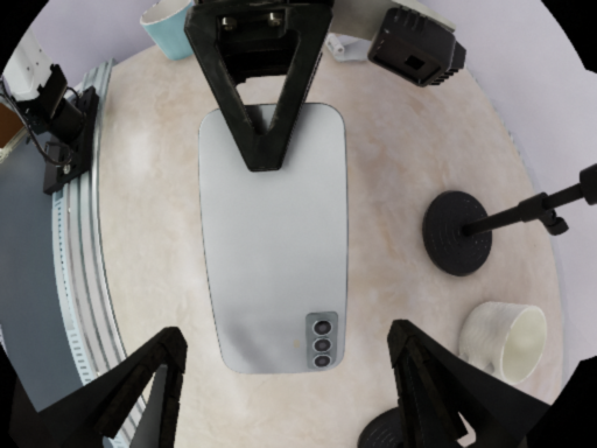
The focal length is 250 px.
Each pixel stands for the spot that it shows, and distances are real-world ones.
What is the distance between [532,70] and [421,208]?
353 mm

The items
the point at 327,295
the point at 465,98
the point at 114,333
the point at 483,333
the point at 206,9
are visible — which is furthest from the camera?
the point at 465,98

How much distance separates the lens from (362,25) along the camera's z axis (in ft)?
0.366

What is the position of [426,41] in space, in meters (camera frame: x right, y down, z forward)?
(0.065, -0.093, 0.090)

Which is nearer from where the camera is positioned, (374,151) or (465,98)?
(374,151)

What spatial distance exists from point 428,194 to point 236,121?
277mm

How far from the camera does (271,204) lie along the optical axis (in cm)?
11.3

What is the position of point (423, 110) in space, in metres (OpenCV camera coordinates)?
(0.193, -0.175, 0.319)

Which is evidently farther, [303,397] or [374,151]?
[374,151]

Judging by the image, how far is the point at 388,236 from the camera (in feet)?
0.921

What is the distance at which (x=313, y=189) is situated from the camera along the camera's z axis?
113 millimetres

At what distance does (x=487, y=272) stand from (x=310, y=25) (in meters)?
0.356

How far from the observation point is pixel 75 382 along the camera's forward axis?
22.9 cm

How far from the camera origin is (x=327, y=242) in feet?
0.384

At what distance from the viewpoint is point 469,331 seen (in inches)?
9.33

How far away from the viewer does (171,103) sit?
321mm

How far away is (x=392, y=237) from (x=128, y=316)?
0.355 meters
